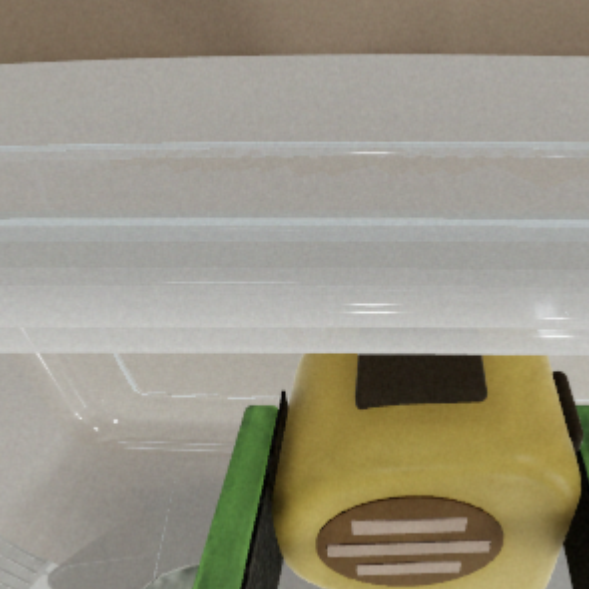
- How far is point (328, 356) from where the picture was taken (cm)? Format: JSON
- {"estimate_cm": 10.6}
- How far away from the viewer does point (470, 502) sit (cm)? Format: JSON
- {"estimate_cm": 9.1}
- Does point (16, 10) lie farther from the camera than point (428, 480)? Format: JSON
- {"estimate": true}
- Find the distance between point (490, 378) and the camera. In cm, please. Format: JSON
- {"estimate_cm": 9.0}
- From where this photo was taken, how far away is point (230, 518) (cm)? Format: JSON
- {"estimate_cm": 9.9}
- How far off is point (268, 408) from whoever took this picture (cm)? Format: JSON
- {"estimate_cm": 11.1}
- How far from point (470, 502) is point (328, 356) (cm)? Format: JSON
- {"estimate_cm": 3.6}
